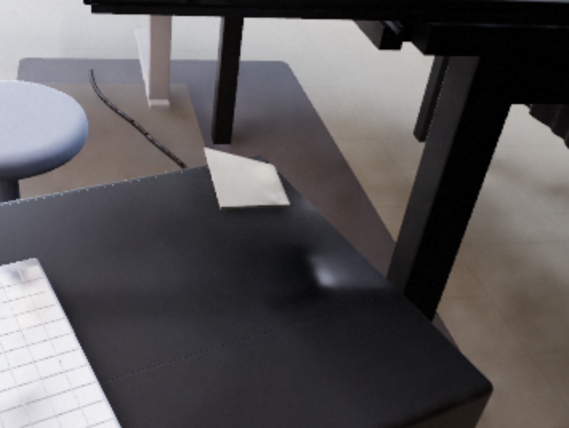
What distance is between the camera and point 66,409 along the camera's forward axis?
1.629 feet

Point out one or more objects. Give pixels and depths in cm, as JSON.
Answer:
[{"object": "flat off-white slab", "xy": [244, 177], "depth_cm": 82.9}]

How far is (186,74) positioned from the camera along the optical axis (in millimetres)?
2279

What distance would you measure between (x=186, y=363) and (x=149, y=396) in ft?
0.156

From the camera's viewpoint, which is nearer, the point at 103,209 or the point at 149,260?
the point at 149,260

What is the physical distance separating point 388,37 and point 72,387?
1.254ft

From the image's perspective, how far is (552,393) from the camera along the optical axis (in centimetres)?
132.3

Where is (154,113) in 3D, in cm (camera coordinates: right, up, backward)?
(-38.0, 29.4, -202.4)

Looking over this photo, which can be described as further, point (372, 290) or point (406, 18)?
point (372, 290)

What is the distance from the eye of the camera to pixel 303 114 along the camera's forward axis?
2146mm

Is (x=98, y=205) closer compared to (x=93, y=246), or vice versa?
(x=93, y=246)

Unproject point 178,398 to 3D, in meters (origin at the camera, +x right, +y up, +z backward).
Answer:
(-0.085, -0.148, -0.548)

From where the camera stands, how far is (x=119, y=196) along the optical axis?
2.523ft

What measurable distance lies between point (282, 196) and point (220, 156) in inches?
4.26

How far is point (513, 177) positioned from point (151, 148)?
998 millimetres

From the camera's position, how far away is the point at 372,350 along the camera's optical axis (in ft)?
2.053

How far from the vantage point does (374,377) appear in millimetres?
599

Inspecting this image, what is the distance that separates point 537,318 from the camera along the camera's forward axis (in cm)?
149.9
